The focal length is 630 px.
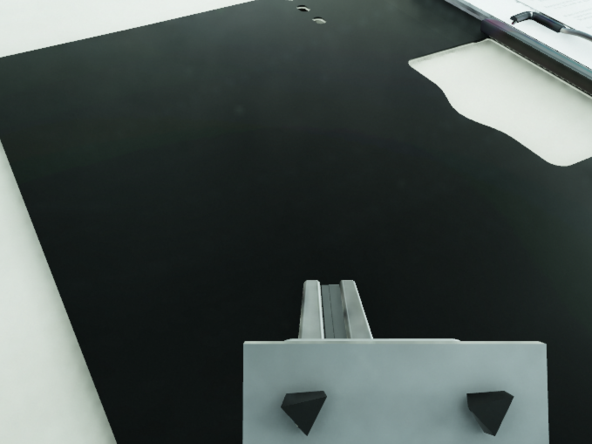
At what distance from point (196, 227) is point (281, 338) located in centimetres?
6.2

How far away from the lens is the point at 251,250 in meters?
0.230

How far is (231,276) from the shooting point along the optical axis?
22.0cm

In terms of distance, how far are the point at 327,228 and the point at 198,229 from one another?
49 millimetres

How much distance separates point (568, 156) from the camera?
0.279m

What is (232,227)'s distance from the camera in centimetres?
23.9

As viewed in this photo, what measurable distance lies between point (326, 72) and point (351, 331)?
8.30 inches

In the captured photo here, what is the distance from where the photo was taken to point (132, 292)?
21.5 cm

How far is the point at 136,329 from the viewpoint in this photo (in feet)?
0.668

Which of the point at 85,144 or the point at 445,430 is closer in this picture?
the point at 445,430

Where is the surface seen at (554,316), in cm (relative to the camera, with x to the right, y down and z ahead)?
(8.5, 3.1, 20.7)

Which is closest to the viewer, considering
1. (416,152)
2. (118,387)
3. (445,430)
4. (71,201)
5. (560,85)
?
(445,430)

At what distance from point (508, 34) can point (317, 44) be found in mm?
104

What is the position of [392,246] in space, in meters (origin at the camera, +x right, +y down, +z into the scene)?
(0.035, 0.009, 0.231)

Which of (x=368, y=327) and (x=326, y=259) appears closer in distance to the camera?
(x=368, y=327)

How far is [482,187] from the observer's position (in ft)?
0.844

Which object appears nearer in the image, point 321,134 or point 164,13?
point 321,134

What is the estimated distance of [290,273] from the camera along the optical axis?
221 mm

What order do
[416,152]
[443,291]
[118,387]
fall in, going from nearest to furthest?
[118,387]
[443,291]
[416,152]

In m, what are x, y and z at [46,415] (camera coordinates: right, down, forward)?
(-0.073, 0.056, 0.185)

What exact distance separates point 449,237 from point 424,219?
1.3 cm

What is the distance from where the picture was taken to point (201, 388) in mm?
187

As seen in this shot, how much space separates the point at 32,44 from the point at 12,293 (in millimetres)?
192
